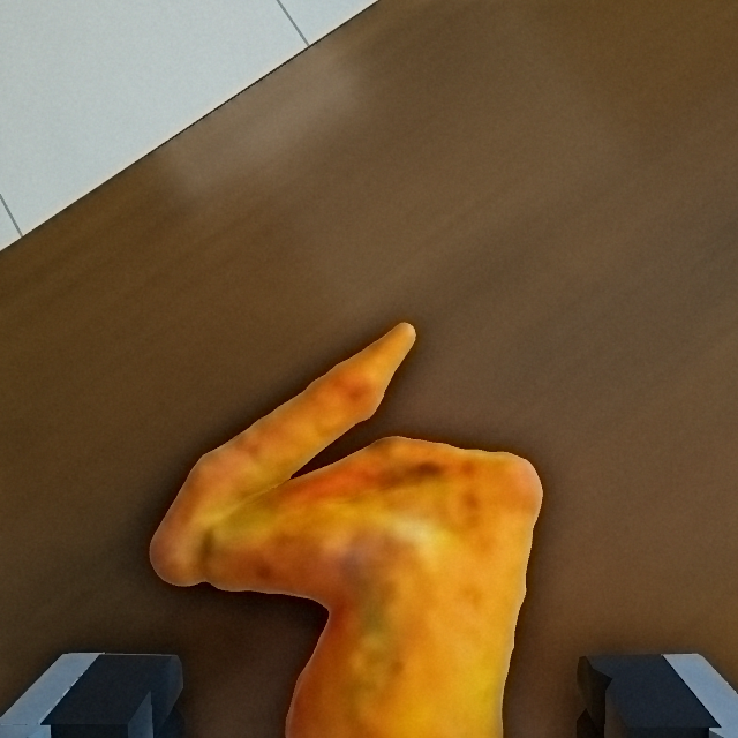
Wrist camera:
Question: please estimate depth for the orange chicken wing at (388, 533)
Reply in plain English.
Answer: In this image, the depth of the orange chicken wing at (388, 533) is roughly 8.4 centimeters.

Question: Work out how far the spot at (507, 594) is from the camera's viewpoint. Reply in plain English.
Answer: The range from the camera to the spot at (507, 594) is 8.2 centimeters.

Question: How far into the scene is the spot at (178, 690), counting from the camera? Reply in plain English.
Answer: The spot at (178, 690) has a depth from the camera of 8.3 centimeters.

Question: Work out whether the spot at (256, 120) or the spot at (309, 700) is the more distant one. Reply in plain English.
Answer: Between the spot at (256, 120) and the spot at (309, 700), the object deeper in the scene is the spot at (256, 120).

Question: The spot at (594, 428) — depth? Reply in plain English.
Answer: The estimated depth of the spot at (594, 428) from the camera is 10.1 centimeters.

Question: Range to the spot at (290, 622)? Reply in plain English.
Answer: Along the camera's viewing axis, the spot at (290, 622) is 9.8 centimeters out.

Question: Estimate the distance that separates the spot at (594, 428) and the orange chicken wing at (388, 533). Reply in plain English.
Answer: From the spot at (594, 428) to the orange chicken wing at (388, 533) it is 4.0 centimeters.

